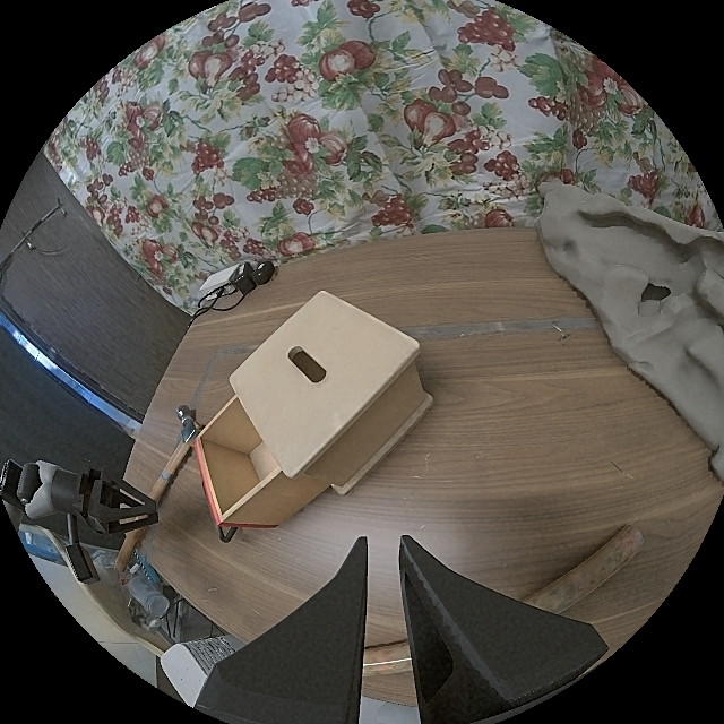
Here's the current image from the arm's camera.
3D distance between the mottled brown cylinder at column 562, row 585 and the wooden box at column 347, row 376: 0.273 m
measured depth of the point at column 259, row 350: 0.275 m
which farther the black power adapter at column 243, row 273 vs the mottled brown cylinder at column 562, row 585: The black power adapter
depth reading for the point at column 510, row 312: 0.324 m
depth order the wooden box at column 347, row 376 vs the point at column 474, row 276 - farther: The point at column 474, row 276
